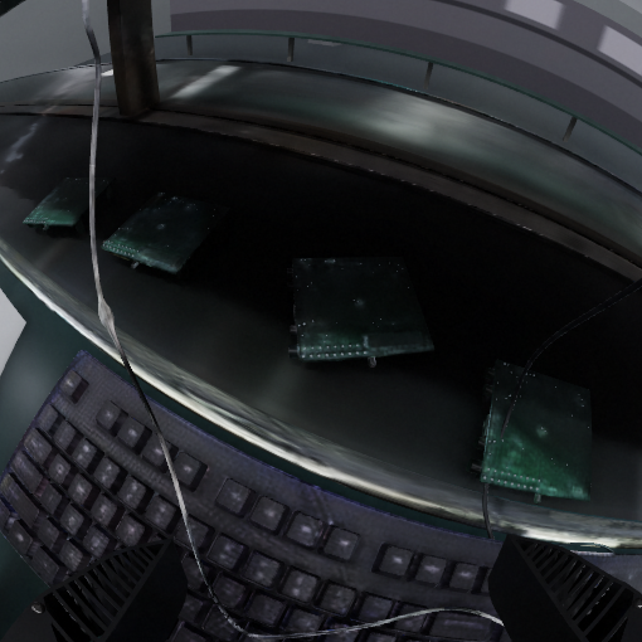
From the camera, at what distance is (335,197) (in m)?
0.356

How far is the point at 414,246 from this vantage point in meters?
0.317

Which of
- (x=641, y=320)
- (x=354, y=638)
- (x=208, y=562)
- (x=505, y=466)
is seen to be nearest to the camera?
(x=354, y=638)

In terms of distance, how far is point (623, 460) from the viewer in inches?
7.48

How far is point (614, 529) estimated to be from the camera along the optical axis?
5.91 inches

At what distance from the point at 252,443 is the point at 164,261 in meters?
0.158

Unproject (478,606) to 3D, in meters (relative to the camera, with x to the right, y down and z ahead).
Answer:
(0.080, 0.154, 0.122)

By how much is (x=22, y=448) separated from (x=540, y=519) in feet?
1.098

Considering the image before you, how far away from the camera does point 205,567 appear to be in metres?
0.128

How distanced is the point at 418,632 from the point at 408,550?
5.1cm

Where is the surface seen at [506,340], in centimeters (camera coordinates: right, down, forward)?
(15.6, 1.9, 25.8)

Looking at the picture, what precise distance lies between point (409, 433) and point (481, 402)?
62 millimetres

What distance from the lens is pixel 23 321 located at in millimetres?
216

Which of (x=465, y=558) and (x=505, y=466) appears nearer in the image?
(x=465, y=558)

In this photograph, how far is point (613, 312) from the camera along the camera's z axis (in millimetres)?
287

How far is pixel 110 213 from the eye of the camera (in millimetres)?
318

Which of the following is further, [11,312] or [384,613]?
[11,312]
